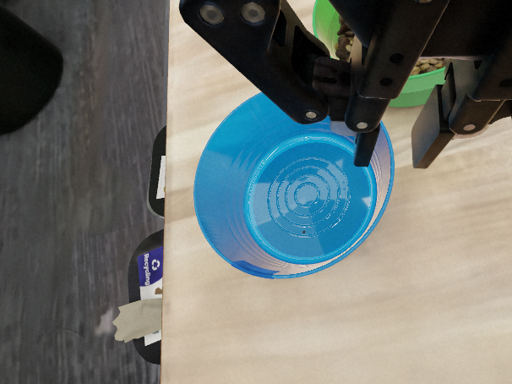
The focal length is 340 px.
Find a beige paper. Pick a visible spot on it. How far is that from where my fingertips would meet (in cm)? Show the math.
Where the fingertips would meet: at (390, 149), depth ≈ 16.4 cm
Beige paper: at (149, 311), depth ≈ 75.3 cm
Ahead = object depth - fingertip depth = 75.3 - 16.4 = 58.9 cm
Right of the fingertips ≈ -37.7 cm
Down from the fingertips ≈ 29.3 cm
Total distance = √(ahead² + right² + down²) = √(58.9² + (-37.7)² + 29.3²) = 75.8 cm
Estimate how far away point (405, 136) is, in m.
0.228
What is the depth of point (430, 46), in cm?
8.7
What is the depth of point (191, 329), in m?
0.228
